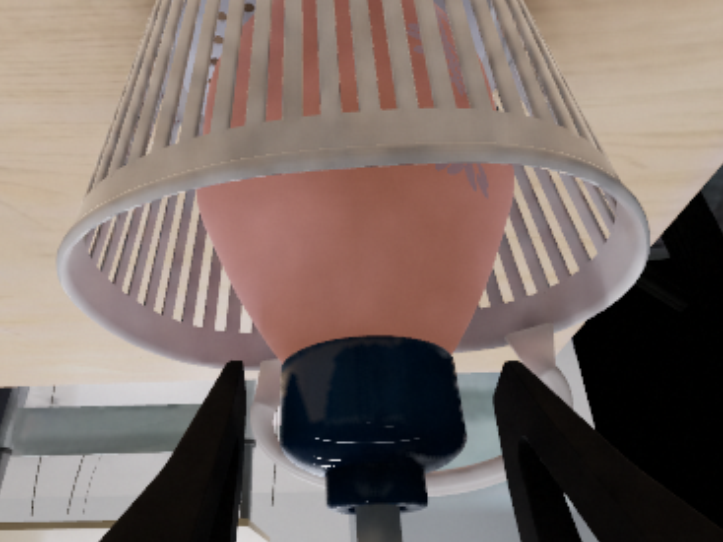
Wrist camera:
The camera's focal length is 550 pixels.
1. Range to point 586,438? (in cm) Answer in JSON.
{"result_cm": 9.8}
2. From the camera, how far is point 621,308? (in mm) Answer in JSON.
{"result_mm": 1308}
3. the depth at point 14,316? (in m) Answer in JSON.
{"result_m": 0.345}
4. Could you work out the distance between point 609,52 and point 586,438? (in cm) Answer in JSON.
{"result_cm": 15.2}
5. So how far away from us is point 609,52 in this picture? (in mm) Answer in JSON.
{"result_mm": 197}
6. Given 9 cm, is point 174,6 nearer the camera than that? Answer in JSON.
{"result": false}
